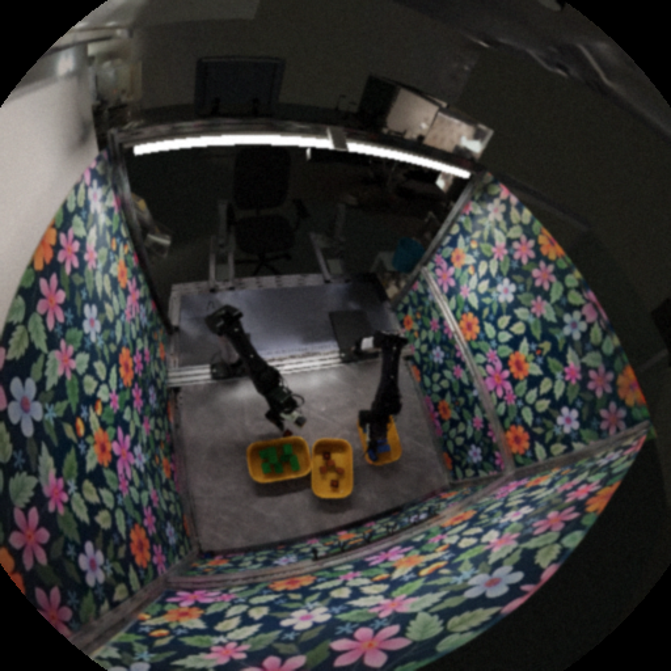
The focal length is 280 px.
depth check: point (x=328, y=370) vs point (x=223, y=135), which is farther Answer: Point (x=328, y=370).
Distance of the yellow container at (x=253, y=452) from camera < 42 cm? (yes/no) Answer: No.
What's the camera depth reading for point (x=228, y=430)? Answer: Approximately 105.2 cm.
